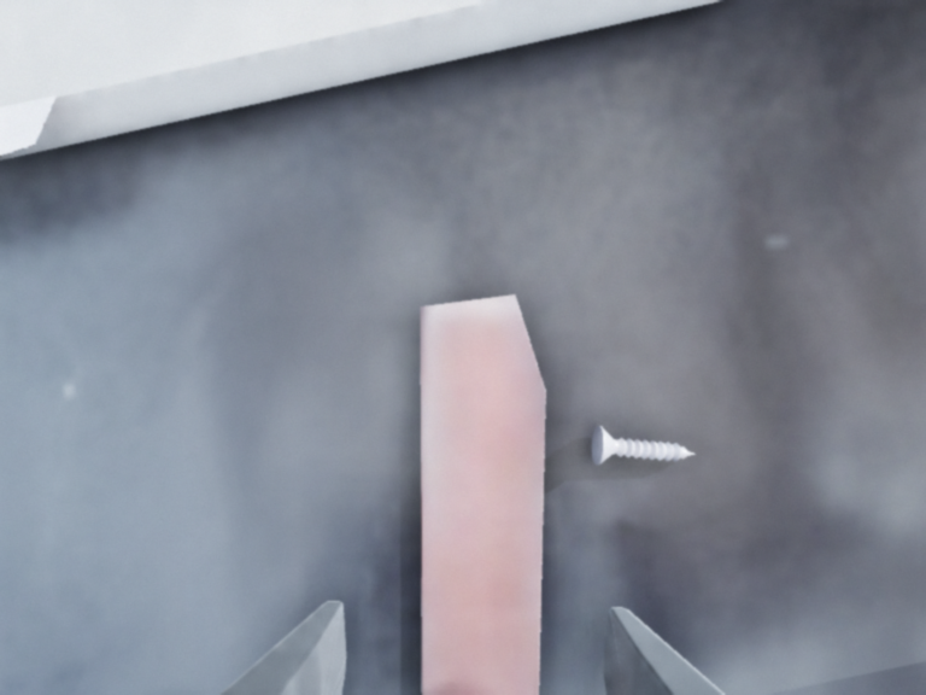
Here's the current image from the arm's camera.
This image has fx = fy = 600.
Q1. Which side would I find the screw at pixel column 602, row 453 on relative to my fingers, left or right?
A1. right

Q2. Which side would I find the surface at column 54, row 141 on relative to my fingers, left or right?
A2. left

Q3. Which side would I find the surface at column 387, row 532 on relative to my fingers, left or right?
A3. left

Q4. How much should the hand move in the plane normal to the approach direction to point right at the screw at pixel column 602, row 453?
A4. 2.4 cm right and 2.6 cm up

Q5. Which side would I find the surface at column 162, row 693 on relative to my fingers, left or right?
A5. left

